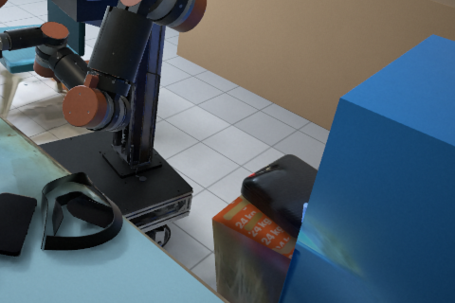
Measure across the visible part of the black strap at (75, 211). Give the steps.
Actual span ≈ 15.5 cm
Opposite edges: (40, 211), (120, 211)
Span in pixels = 120 - 40 = 80 px
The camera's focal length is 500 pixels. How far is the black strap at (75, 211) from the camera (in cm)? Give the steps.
Depth = focal length · actual span / span in pixels = 500 · 15.5 / 80 = 96.9 cm
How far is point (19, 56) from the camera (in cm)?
244.7
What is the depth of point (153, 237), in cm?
202.1
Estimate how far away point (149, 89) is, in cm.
182.1
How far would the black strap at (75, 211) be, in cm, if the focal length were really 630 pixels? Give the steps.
Depth = focal length · actual span / span in pixels = 630 · 15.5 / 80 = 122.1 cm
